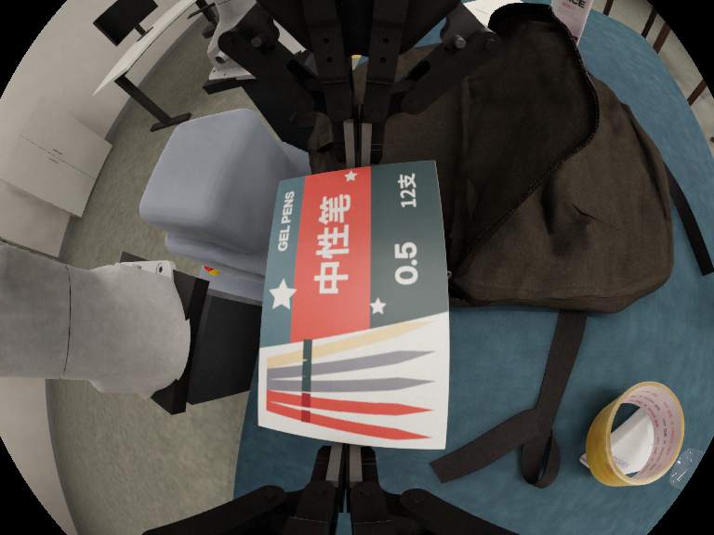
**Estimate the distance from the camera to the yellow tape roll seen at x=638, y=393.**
About 13.0 cm.

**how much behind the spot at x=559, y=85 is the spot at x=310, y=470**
About 11.2 cm.

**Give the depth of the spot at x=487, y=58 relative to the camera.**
About 8.3 cm.

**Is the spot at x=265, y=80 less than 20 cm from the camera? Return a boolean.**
True

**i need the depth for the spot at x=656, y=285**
About 14.8 cm.

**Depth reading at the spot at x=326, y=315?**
About 13.1 cm.

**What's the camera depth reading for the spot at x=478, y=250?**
About 16.3 cm.

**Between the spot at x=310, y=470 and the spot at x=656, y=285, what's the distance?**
About 39.0 cm.

